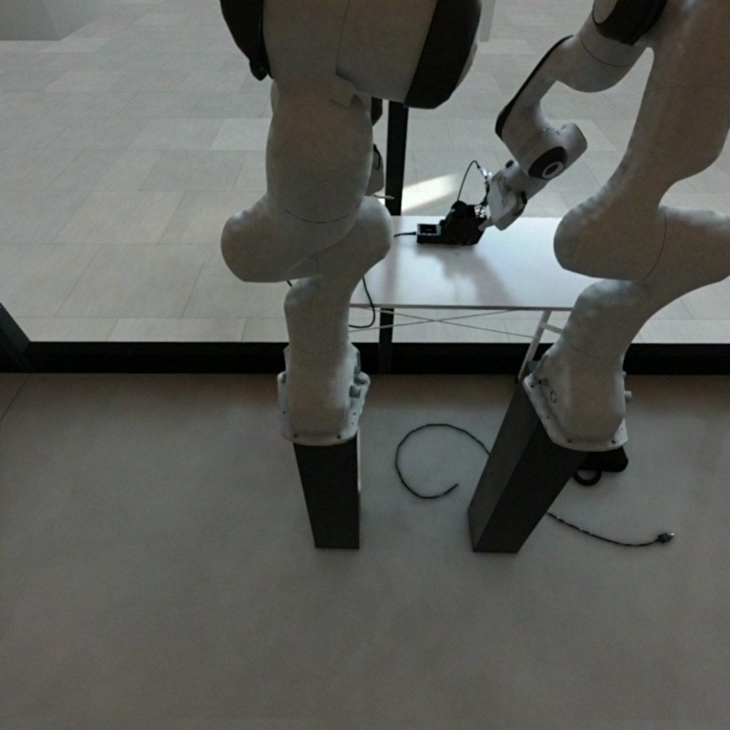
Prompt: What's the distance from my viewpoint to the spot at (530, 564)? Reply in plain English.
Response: It's roughly 1.42 meters from the lens.

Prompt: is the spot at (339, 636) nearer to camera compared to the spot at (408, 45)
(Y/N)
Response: N

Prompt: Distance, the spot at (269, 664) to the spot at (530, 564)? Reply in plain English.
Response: Just about 0.82 meters.

